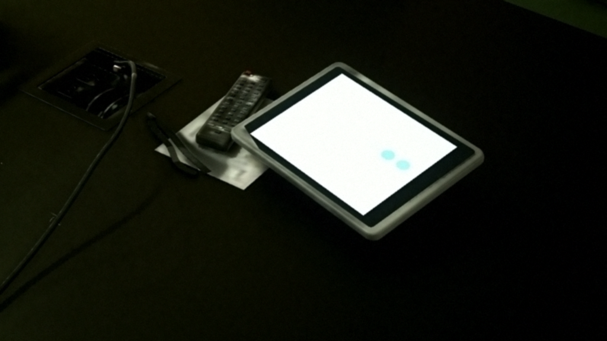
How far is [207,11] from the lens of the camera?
6.131ft

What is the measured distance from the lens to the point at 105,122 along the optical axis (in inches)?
63.41

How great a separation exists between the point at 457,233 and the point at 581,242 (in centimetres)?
15.4

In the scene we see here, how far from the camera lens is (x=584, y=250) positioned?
149.5 centimetres

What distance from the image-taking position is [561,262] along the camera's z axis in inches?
58.00

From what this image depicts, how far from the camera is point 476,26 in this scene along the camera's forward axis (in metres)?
1.910

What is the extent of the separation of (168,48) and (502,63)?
497mm

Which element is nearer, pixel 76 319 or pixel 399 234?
pixel 76 319

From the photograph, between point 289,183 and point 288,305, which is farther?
point 289,183

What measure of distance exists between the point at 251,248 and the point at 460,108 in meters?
0.437

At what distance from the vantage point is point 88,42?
1.765 meters

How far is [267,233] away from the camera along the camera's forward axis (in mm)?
1464

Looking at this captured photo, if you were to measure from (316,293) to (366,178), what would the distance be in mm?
173

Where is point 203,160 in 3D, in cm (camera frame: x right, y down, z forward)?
(-12.8, -1.3, 156.4)

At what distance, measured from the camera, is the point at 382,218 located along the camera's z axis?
4.713 feet

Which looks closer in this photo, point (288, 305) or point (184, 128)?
point (288, 305)

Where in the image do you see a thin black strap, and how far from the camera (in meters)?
(182, 168), 1.541 meters

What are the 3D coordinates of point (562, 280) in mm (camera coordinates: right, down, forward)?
(306, 130, 1447)

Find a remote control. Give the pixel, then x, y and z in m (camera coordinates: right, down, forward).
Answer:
(249, 84), at (-0.074, -0.119, 1.683)

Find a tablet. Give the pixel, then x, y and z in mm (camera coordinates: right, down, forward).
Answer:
(385, 163), at (101, -8, 1500)
